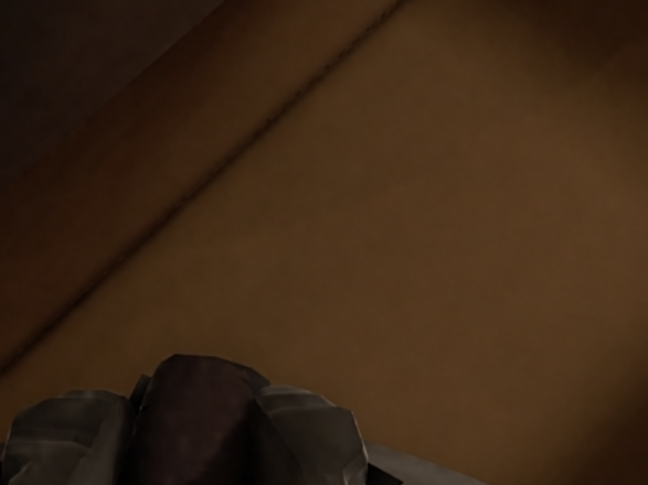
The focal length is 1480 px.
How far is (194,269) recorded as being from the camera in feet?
0.589

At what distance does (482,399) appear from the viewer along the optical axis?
6.86 inches

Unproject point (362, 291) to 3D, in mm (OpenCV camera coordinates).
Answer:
(5, 6, 179)

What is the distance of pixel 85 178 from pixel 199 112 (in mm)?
18

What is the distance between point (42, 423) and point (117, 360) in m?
0.070

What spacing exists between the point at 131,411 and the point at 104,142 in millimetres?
43

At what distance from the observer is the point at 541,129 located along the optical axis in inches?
7.36

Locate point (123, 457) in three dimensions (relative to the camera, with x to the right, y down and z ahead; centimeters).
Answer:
(-1.6, 1.7, 11.5)

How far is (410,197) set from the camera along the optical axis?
0.183 m

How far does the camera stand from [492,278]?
180 mm

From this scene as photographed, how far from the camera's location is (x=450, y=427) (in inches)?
6.81

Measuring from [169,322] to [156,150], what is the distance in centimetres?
2.3

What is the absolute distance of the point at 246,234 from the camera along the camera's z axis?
7.14 inches

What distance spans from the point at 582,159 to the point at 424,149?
1.9 centimetres

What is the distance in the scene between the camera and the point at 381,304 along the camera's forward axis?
17.8 centimetres

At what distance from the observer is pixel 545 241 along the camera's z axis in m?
0.181

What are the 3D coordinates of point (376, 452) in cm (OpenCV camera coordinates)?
(0.4, 1.5, 10.5)
